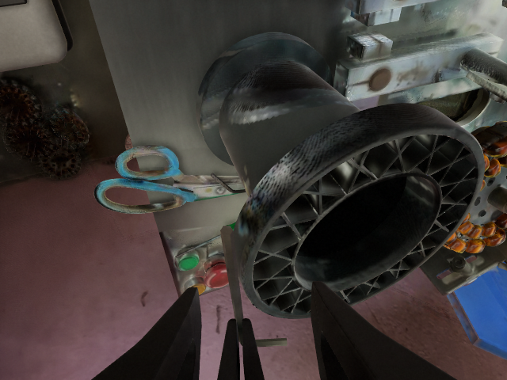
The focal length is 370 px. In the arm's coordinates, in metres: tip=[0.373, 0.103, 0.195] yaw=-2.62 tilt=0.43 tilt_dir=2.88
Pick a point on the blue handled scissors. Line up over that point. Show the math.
Blue handled scissors: at (136, 180)
Going straight down, the gripper lands at: (145, 35)
Error right in the picture ≈ -0.036 m
Error up in the picture ≈ -0.125 m
Picture right, in the arm's axes = (cos(yaw), sin(yaw)) = (cos(-2.62), sin(-2.62)) = (-0.867, -0.498)
Picture up, in the arm's axes = (-sin(yaw), cos(yaw)) = (0.498, -0.867)
Move = error right × picture right + error up × picture up = -0.036 × (-0.867, -0.498) + (-0.125) × (0.498, -0.867) = (-0.031, 0.126) m
Goal = tip + move = (0.373, 0.103) + (-0.031, 0.126) = (0.342, 0.229) m
Length of the move = √((-0.031)² + 0.126²) = 0.130 m
Already lined up (within 0.02 m)? 0.130 ≥ 0.02, so no
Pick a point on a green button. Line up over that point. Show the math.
Green button: at (192, 263)
Going straight down, the gripper lands at: (145, 35)
Error right in the picture ≈ -0.002 m
Error up in the picture ≈ -0.265 m
Picture right, in the arm's axes = (cos(yaw), sin(yaw)) = (cos(-2.62), sin(-2.62)) = (-0.867, -0.498)
Picture up, in the arm's axes = (-sin(yaw), cos(yaw)) = (0.498, -0.867)
Move = error right × picture right + error up × picture up = -0.002 × (-0.867, -0.498) + (-0.265) × (0.498, -0.867) = (-0.130, 0.231) m
Goal = tip + move = (0.373, 0.103) + (-0.130, 0.231) = (0.243, 0.334) m
Length of the move = √((-0.130)² + 0.231²) = 0.265 m
Already lined up (within 0.02 m)? 0.265 ≥ 0.02, so no
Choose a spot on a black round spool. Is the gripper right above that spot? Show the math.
Black round spool: at (376, 176)
Going straight down, the gripper lands at: (145, 35)
Error right in the picture ≈ 0.088 m
Error up in the picture ≈ -0.024 m
Picture right, in the arm's axes = (cos(yaw), sin(yaw)) = (cos(-2.62), sin(-2.62)) = (-0.867, -0.498)
Picture up, in the arm's axes = (-sin(yaw), cos(yaw)) = (0.498, -0.867)
Move = error right × picture right + error up × picture up = 0.088 × (-0.867, -0.498) + (-0.024) × (0.498, -0.867) = (-0.088, -0.023) m
Goal = tip + move = (0.373, 0.103) + (-0.088, -0.023) = (0.285, 0.080) m
Length of the move = √((-0.088)² + (-0.023)²) = 0.091 m
Lined up (within 0.02 m)? 0.091 ≥ 0.02, so no
